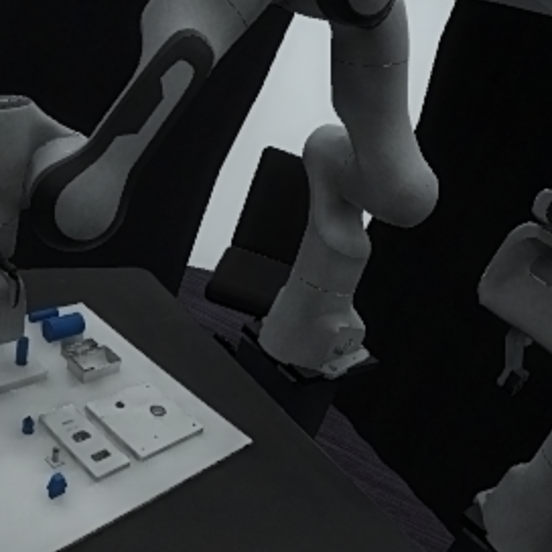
Which of the surface at (124, 471) and the white task board seen at (126, 400) is the camera farther from?

white task board seen at (126, 400)

Find the real distance, not the image one, between the white task board seen at (126, 400) and the surface at (281, 283). [metres]

1.367

Range to the surface at (53, 512), in metres?

0.507

Is the surface at (220, 402) or the surface at (210, 481) the nearer one?

surface at (210, 481)

Give me the range from the camera to the surface at (134, 394). [metres]

0.717

The surface at (281, 283) vs the surface at (151, 518): is the first one farther from the camera? Write 1 for yes and 0 for no.

1

